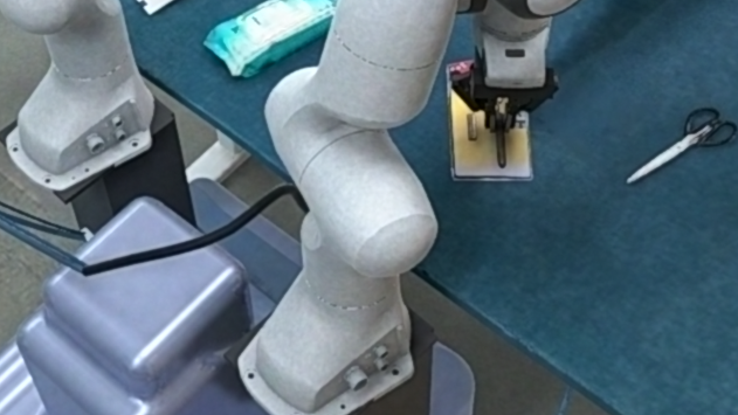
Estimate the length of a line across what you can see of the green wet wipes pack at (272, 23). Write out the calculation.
Real span ~ 9.4 cm
Edges: (262, 3), (289, 56)
Span in pixels = sqrt((289 - 262)**2 + (56 - 3)**2) = 59 px
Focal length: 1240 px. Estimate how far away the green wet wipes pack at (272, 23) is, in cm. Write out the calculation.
Depth = focal length * real span / span in pixels = 1240 * 9.4 / 59 = 197.6 cm
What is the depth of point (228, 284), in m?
1.583
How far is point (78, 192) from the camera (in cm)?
173.1
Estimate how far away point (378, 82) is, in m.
1.147
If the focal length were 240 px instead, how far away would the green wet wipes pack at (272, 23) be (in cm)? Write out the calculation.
Depth = focal length * real span / span in pixels = 240 * 9.4 / 59 = 38.2 cm
